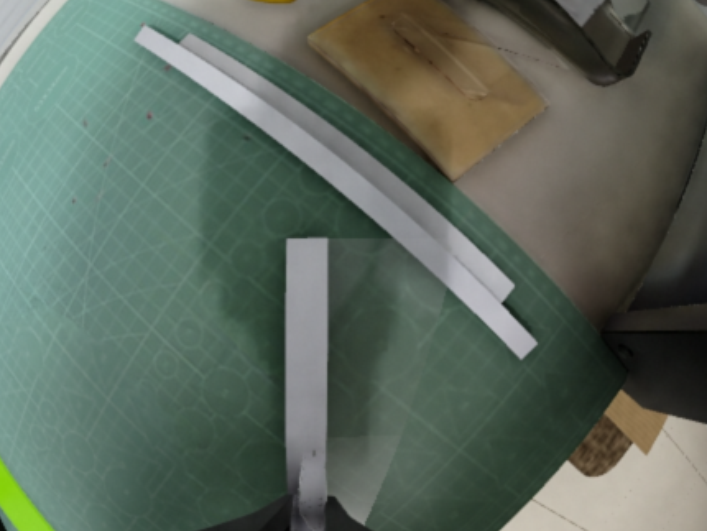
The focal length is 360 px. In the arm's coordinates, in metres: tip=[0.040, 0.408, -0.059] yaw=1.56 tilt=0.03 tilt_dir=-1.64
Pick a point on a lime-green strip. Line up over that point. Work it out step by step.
Lime-green strip: pixel (15, 500)
Where the gripper would land: (316, 470)
Offset right in the picture ~ -0.231 m
Offset up in the picture ~ -0.067 m
Picture right, in the arm's axes = (cos(yaw), sin(yaw)) = (cos(1.56), sin(1.56)) = (0.011, 1.000)
Picture up, in the arm's axes = (-sin(yaw), cos(yaw)) = (-1.000, 0.011)
Move = offset right * picture right + offset up * picture up = -0.231 * (0.011, 1.000) + (-0.067) * (-1.000, 0.011) = (0.064, -0.232) m
Target = tip + move = (0.040, 0.408) + (0.064, -0.232) = (0.104, 0.176) m
Distance to move = sqrt(0.064**2 + (-0.232)**2) = 0.241 m
Lined up before the move (within 0.02 m)? 0.241 >= 0.02, so no
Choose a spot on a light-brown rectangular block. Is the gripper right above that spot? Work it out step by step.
Light-brown rectangular block: pixel (446, 104)
Where the gripper would land: (316, 470)
Offset right in the picture ~ 0.058 m
Offset up in the picture ~ 0.171 m
Picture right, in the arm's axes = (cos(yaw), sin(yaw)) = (cos(1.56), sin(1.56)) = (0.011, 1.000)
Picture up, in the arm's axes = (-sin(yaw), cos(yaw)) = (-1.000, 0.011)
Move = offset right * picture right + offset up * picture up = 0.058 * (0.011, 1.000) + 0.171 * (-1.000, 0.011) = (-0.170, 0.060) m
Target = tip + move = (0.040, 0.408) + (-0.170, 0.060) = (-0.130, 0.468) m
Distance to move = sqrt((-0.170)**2 + 0.060**2) = 0.180 m
Lined up (within 0.02 m)? 0.180 >= 0.02, so no
